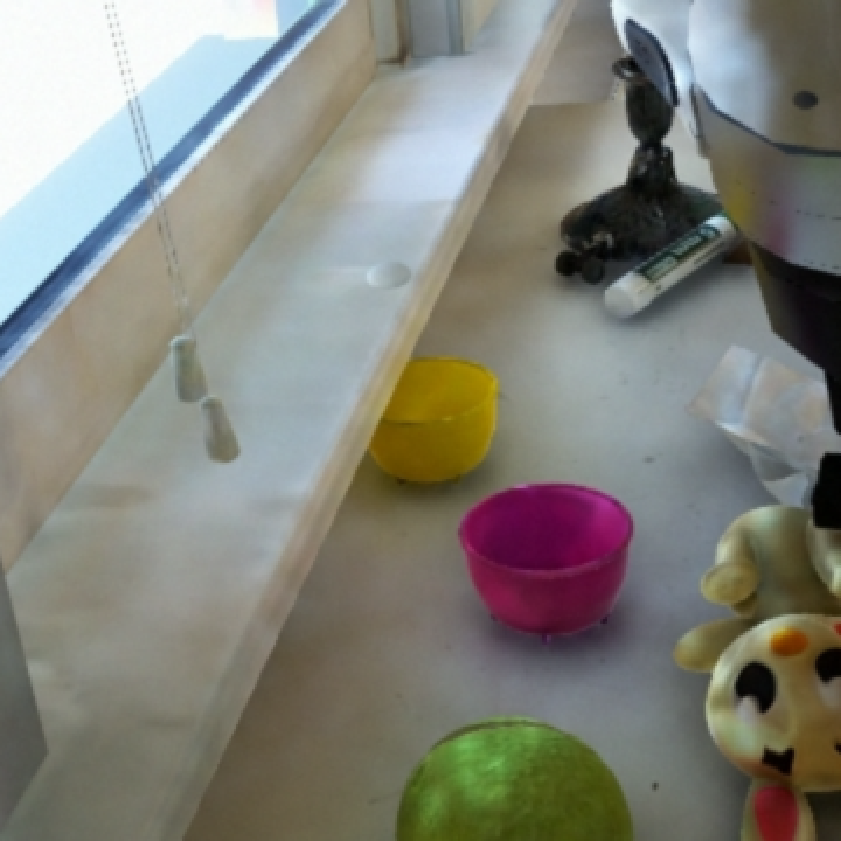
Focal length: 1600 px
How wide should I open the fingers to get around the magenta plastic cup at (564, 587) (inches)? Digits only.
2
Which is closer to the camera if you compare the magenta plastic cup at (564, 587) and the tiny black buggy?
magenta plastic cup
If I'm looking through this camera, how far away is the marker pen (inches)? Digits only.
30
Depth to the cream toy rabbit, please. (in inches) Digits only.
19
